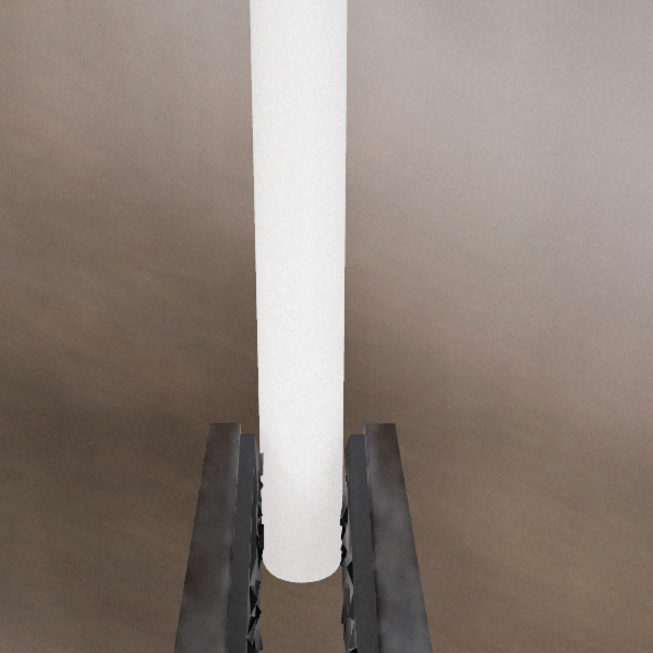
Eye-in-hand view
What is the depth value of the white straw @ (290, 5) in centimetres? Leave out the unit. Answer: 10.8
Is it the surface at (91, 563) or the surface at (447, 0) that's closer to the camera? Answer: surface at (447, 0)
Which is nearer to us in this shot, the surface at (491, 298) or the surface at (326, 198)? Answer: surface at (326, 198)
